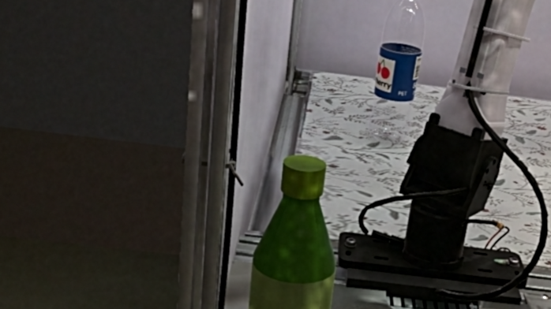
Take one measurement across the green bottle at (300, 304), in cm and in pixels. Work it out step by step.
True span: about 5.9 cm
Opposite edges: (249, 298), (330, 308)
Apparent span = sqrt((330 - 249)^2 + (308 - 298)^2) = 82 px
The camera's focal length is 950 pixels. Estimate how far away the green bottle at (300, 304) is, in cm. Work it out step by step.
Depth = focal length * true span / apparent span = 950 * 5.9 / 82 = 68.4 cm
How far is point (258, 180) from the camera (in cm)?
128.4
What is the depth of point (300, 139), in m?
1.378
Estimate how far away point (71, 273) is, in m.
0.934
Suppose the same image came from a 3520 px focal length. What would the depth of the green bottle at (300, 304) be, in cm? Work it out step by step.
Depth = focal length * true span / apparent span = 3520 * 5.9 / 82 = 253.3 cm
